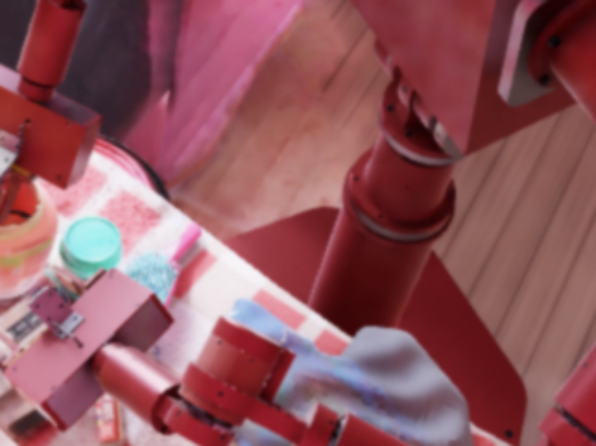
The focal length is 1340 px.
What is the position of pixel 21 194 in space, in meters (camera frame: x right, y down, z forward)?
(-0.304, -0.031, 1.467)

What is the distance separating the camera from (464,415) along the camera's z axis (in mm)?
1469

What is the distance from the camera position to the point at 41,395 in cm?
118.6

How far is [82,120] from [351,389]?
40.9 centimetres

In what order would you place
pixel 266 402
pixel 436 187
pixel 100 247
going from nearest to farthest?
pixel 266 402, pixel 100 247, pixel 436 187

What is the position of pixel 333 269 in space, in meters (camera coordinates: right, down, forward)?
(0.047, 0.063, 1.790)

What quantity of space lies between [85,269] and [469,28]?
19.77 inches

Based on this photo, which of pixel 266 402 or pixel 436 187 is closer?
pixel 266 402

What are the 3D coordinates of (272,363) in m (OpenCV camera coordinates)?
(-0.021, 0.115, 1.102)

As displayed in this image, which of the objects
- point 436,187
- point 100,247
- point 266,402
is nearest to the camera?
point 266,402

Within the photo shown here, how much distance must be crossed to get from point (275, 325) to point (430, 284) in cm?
76.7

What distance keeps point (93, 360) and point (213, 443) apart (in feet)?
0.556

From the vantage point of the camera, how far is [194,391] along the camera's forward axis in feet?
3.569

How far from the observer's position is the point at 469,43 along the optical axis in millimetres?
1225

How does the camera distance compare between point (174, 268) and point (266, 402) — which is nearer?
point (266, 402)

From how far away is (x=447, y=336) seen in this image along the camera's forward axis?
2155mm

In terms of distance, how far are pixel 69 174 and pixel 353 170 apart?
46.0 centimetres

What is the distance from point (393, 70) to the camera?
4.950ft

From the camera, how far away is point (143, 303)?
1.216 m

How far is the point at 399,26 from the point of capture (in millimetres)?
1362

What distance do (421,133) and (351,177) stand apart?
0.162 meters

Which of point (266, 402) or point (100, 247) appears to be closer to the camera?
point (266, 402)

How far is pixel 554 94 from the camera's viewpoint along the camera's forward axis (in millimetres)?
1348
